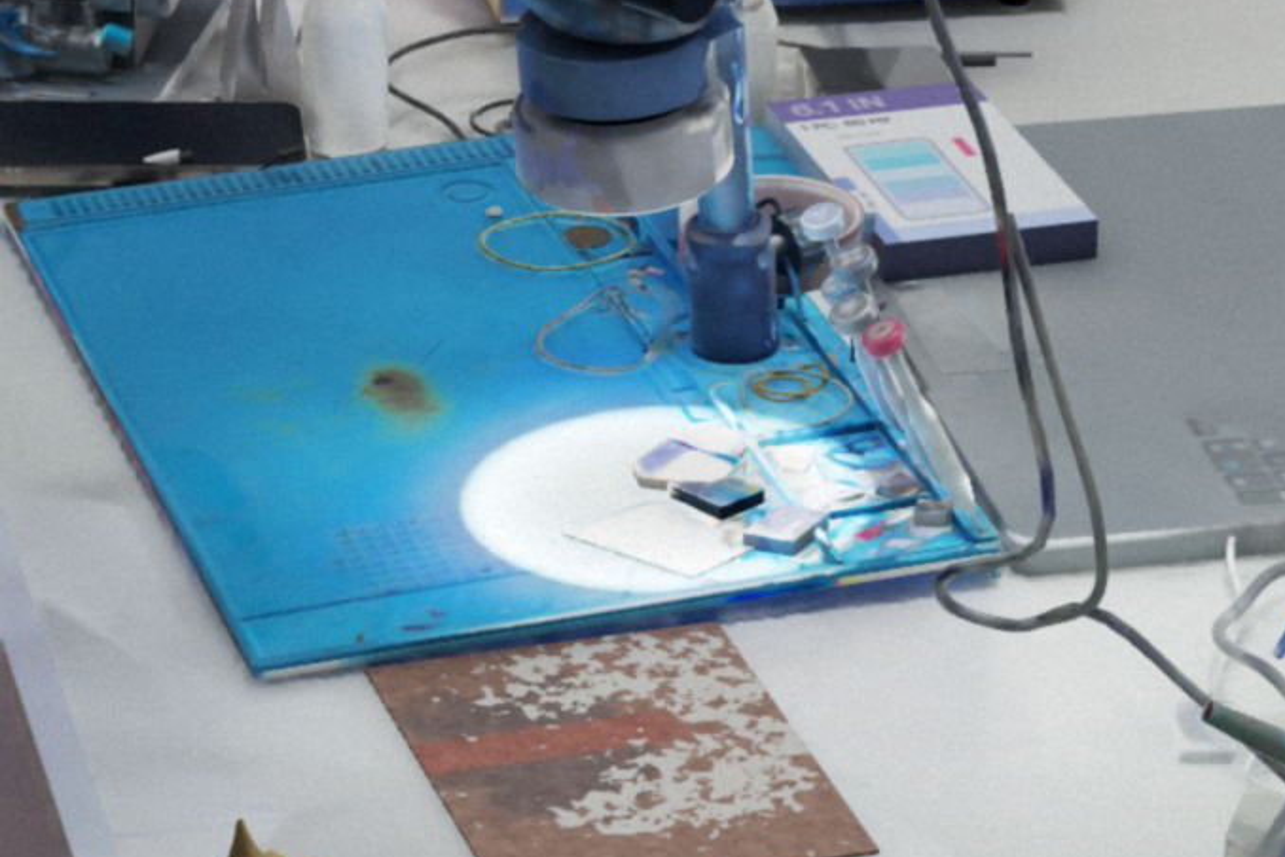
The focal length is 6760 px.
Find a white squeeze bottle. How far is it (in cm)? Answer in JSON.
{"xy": [355, 109], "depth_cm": 323.1}
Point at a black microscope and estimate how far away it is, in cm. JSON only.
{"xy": [626, 99], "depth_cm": 275.3}
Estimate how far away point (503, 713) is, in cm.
271.7
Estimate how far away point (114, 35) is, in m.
3.28
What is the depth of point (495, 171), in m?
3.19
